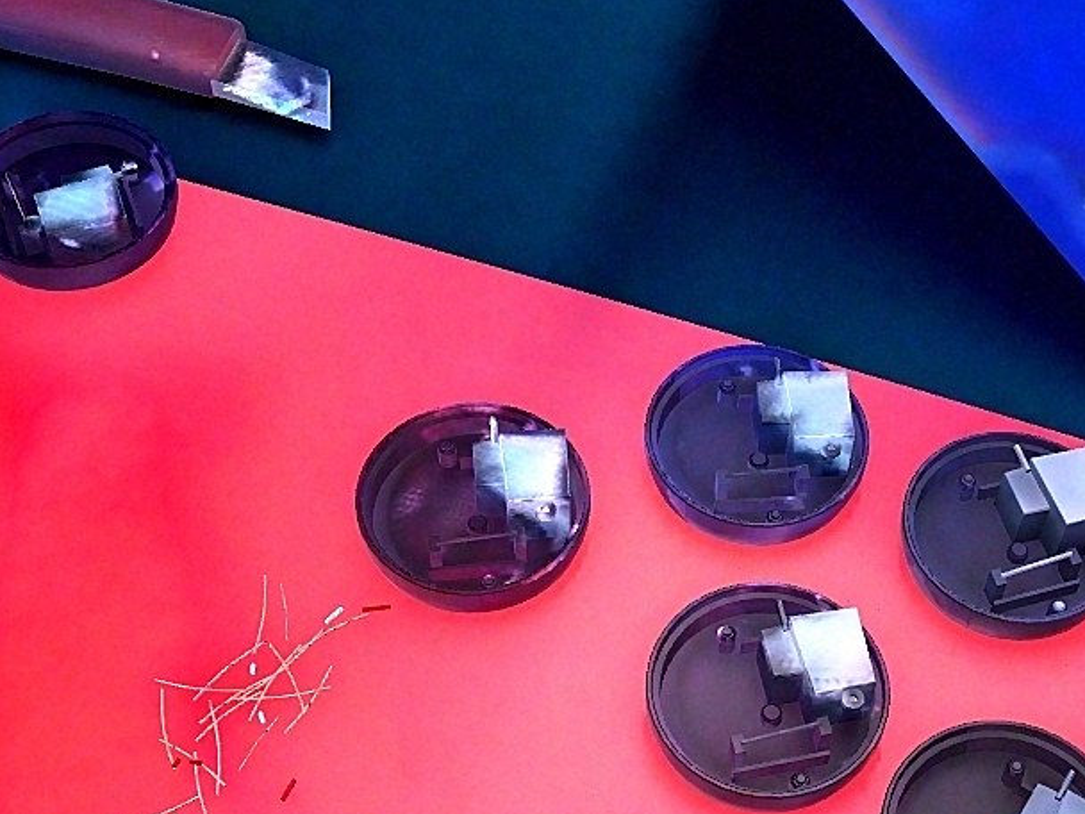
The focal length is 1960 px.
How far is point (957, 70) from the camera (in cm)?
51.4
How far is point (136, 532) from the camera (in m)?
0.54
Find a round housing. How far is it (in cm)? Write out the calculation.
Location: (768, 732)
Endpoints: (646, 697), (890, 697)
Apparent span = 890 - 646 = 244 px
Physical span: about 6.4 cm
Depth = focal length * physical span / apparent span = 1960 * 6.4 / 244 = 51.4 cm
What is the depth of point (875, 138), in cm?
65.2
